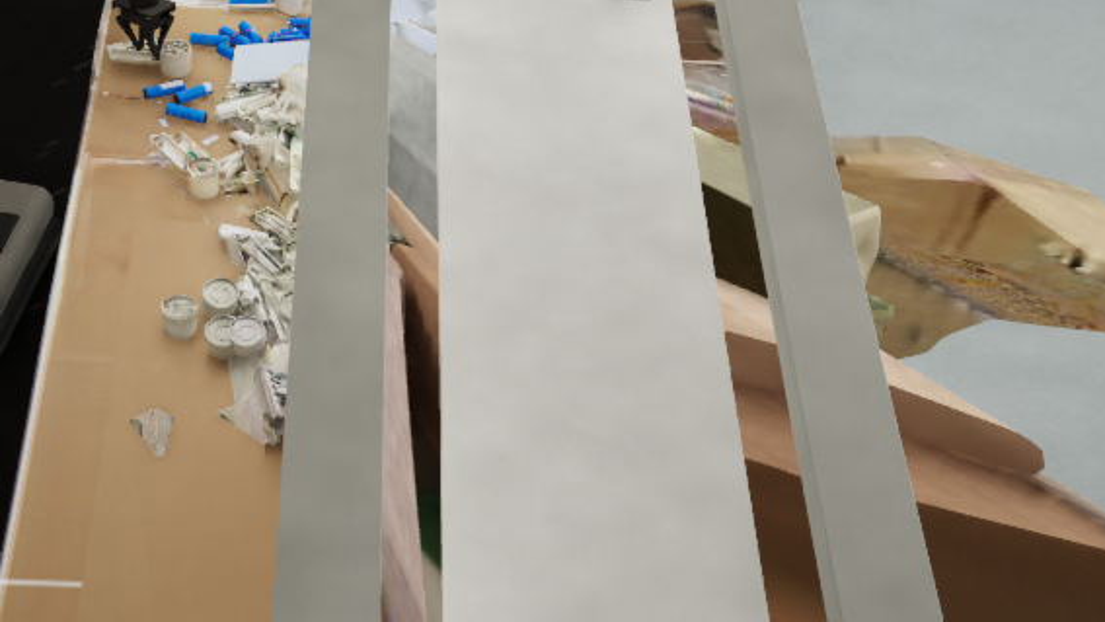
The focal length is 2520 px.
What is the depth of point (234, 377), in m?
3.965
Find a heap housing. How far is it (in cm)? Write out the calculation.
Pixel: (256, 160)
Edge pixels: (237, 190), (266, 134)
Size in the image = √((266 - 237)² + (190 - 134)²) = 63 px
Actual size ≈ 11.0 cm
Depth = focal length · actual size / size in the image = 2520 · 11.0 / 63 = 440.0 cm
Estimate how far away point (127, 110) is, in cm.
453.4
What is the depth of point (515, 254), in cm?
310.8
